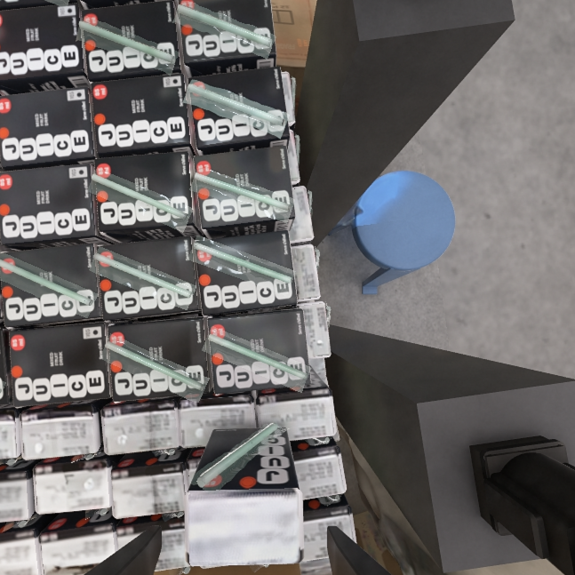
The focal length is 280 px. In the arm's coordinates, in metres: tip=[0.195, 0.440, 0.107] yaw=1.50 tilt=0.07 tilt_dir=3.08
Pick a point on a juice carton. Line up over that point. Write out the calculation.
Juice carton: pixel (258, 473)
Where the gripper would land: (250, 460)
Offset right in the picture ≈ 0.005 m
Offset up in the picture ≈ 0.021 m, ignoring height (the point only appears below the landing spot because of the viewpoint)
Picture right, in the arm's axes = (cos(yaw), sin(yaw)) = (cos(1.50), sin(1.50)) = (0.071, 0.997)
Picture up, in the arm's axes = (-sin(yaw), cos(yaw)) = (-0.997, 0.071)
Move = offset right × picture right + offset up × picture up = 0.005 × (0.071, 0.997) + 0.021 × (-0.997, 0.071) = (-0.021, 0.006) m
Goal = tip + move = (0.195, 0.440) + (-0.021, 0.006) = (0.174, 0.446) m
Length of the move = √((-0.021)² + 0.006²) = 0.022 m
Lined up before the move (within 0.02 m)? 0.022 ≥ 0.02, so no
